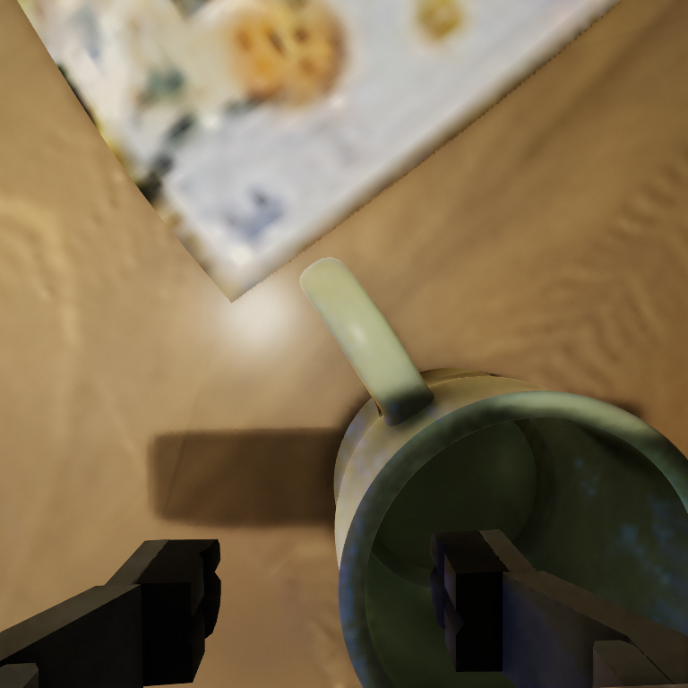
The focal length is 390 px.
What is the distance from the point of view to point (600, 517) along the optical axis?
13.9cm

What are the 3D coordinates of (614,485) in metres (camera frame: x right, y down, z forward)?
(0.091, 0.047, 0.129)

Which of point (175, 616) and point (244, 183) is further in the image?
point (244, 183)

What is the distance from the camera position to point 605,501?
0.446 feet

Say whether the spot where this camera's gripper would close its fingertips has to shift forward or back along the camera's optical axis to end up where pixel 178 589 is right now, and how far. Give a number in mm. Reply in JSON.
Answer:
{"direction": "back", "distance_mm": 20}

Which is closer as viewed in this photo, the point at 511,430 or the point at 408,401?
the point at 408,401

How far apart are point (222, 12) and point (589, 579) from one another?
26.4cm

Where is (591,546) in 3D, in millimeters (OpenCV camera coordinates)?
(90, 74, 140)

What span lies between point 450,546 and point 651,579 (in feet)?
0.283

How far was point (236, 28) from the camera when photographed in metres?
0.163

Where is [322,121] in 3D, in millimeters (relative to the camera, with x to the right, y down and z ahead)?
(-9, -96, 167)

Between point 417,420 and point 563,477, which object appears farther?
point 563,477

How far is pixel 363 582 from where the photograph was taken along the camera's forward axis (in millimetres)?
96

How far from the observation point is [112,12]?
16.1cm

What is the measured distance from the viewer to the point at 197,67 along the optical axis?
0.163 m

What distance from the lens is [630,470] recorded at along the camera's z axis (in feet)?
0.375

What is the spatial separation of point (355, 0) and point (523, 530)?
0.241 m

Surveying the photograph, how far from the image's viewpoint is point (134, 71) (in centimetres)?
16.2

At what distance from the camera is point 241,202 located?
167 mm

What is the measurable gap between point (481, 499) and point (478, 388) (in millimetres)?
79

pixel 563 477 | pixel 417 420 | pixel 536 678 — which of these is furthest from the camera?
pixel 563 477

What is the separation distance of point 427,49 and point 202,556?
0.203 metres

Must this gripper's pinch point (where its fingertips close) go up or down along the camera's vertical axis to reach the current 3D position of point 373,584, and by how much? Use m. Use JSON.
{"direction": "down", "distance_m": 0.038}

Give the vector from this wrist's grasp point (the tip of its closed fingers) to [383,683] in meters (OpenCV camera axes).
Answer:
(0.014, 0.036, 0.011)

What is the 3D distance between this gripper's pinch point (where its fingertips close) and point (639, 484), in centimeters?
9.6

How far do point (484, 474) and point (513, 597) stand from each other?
0.108m

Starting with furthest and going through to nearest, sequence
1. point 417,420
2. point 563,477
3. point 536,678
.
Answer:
point 563,477 → point 417,420 → point 536,678
